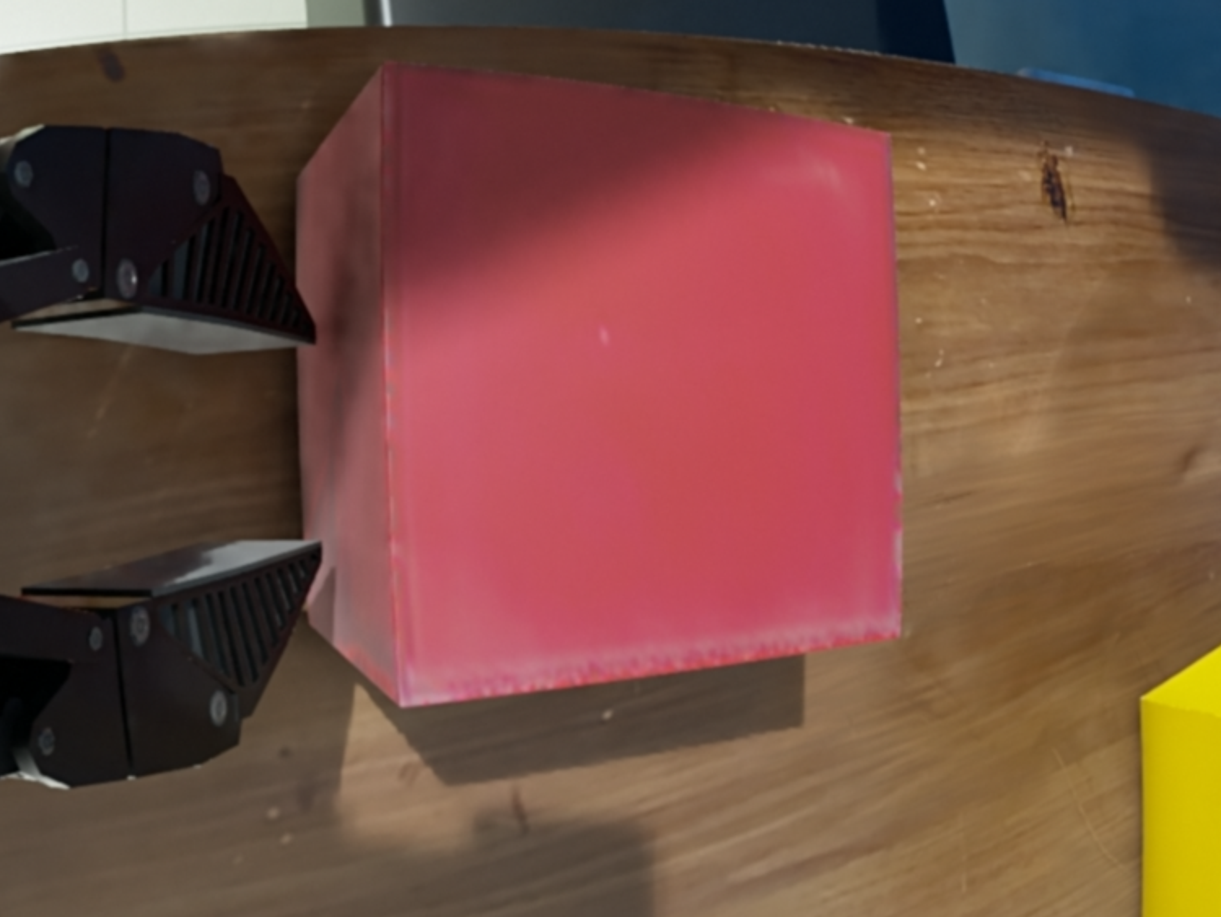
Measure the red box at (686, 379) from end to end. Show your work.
Real size ≈ 13.0 cm
Edge pixels: (297, 385), (900, 377)
Size in pixels = √((900 - 297)² + (385 - 377)²) = 603 px
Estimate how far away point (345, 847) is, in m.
0.259
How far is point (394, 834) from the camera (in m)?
0.265
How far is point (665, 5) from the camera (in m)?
0.777
